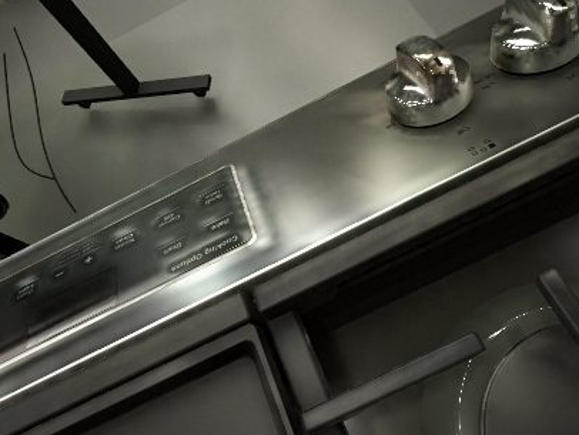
Question: Any idea how far the spot at column 318, row 425 is from the stove knob at pixel column 535, row 27? Round it. Reply in plain English.
Answer: They're about 0.24 m apart.

Question: Any idea how far the spot at column 255, row 412 is from the spot at column 422, row 190? Round it. Reply in plain English.
Answer: They're about 0.14 m apart.

Question: Any idea how far the spot at column 418, row 297 is from the spot at column 449, row 94? Round it. Reply in plain English.
Answer: They're about 0.12 m apart.

Question: Any idea how far the spot at column 10, row 188 is from the spot at column 22, row 233? Round it. Reply in plain English.
Answer: They're about 0.23 m apart.

Question: Quick one: depth of the stove knob at pixel column 535, row 27? Round it. Reply in plain English.
Answer: It's about 0.24 m away.

Question: The spot at column 255, row 412 vs the spot at column 418, row 297, which is nearer the lens? Reply in plain English.
Answer: The nearer one is the spot at column 255, row 412.

Question: Depth estimate for the spot at column 422, row 190, please. Round it. Reply in plain English.
Answer: Depth: 0.23 m.

Question: what is distance of the spot at column 318, row 425 to the camera
Round it. Reply in plain English.
Answer: 0.17 m from the camera.

